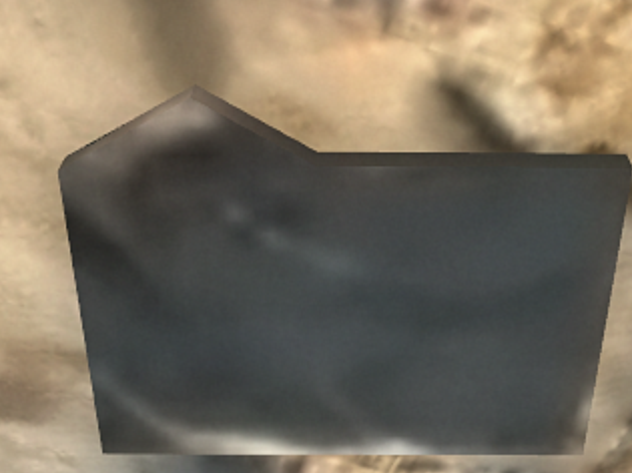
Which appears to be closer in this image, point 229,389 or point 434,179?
point 434,179

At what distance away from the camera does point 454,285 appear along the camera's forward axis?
12.5cm

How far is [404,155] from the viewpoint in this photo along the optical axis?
0.117 m

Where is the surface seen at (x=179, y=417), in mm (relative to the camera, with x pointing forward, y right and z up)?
(141, -20, -26)

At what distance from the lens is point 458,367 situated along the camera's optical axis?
0.133 m

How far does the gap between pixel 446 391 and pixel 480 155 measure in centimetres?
3.8

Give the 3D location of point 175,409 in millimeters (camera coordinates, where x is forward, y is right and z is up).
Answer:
(140, -20, -25)

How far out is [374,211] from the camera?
0.119 metres

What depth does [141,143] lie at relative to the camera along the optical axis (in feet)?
0.377

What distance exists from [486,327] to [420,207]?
22mm

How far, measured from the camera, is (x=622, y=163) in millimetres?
114

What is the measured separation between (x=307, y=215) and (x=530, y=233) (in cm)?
2.9

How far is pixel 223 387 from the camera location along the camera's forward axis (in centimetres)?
13.7

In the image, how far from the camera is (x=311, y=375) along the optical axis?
0.135 metres

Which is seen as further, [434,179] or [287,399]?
[287,399]

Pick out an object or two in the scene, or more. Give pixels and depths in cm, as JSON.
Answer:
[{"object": "dark blue-grey flat plate", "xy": [374, 279], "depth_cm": 12.5}]
